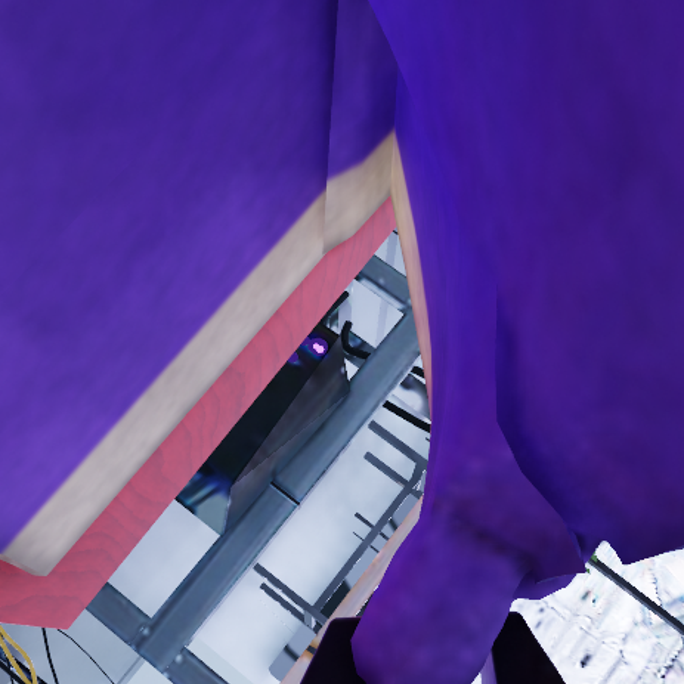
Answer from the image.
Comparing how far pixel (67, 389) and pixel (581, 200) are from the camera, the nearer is pixel (581, 200).
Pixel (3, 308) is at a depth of 4.1 inches.
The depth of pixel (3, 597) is 6.6 inches.
